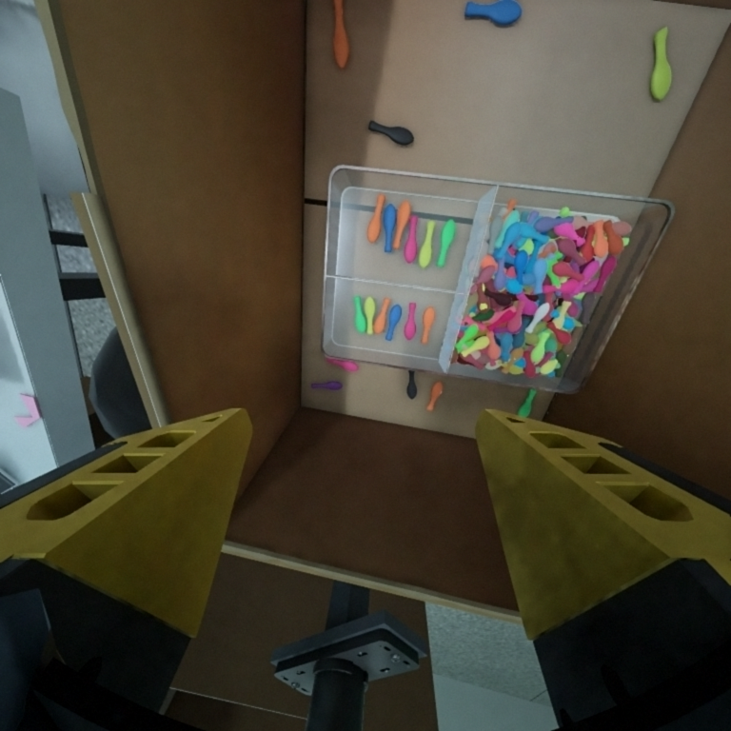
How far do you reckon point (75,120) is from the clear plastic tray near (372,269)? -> ~9 inches
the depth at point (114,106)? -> ~4 inches
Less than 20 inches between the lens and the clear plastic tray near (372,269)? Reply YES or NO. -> YES
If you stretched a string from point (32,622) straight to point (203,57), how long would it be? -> ~9 inches
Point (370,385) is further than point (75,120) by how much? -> ~10 inches
